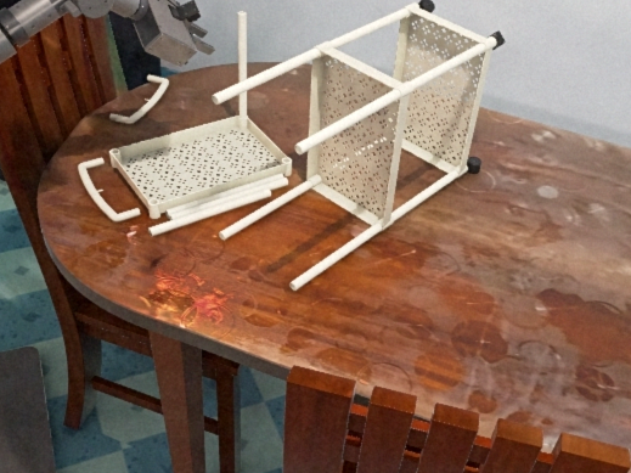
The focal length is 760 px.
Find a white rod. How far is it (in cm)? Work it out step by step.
Location: (223, 207)
Opposite edges: (149, 232), (270, 192)
Size in the image = √((270 − 149)² + (232 − 192)²) = 127 px
Real size ≈ 24.6 cm
Distance = focal length × real size ÷ size in the image = 760 × 24.6 ÷ 127 = 147.2 cm
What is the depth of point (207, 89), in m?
1.746
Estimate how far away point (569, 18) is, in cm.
247.0
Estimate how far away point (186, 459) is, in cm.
169.1
